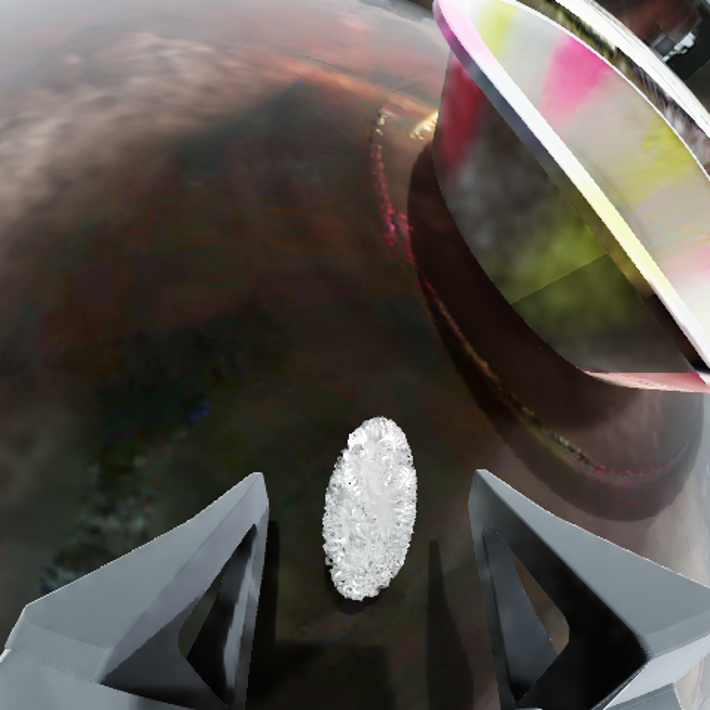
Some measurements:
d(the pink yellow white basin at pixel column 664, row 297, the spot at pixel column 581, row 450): 13 centimeters
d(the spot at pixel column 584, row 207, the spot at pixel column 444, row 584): 15 centimeters
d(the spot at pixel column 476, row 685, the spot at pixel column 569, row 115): 41 centimeters
